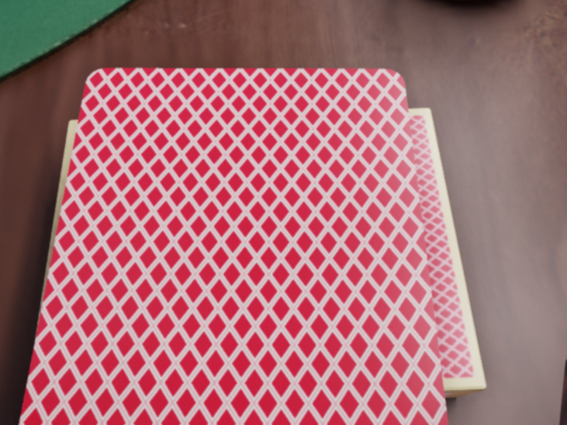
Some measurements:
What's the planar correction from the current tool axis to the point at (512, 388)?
5.9 cm right / 3.5 cm down
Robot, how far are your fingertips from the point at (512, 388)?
8.1 cm
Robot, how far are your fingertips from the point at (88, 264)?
3.4 cm
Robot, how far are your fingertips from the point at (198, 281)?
2.0 cm
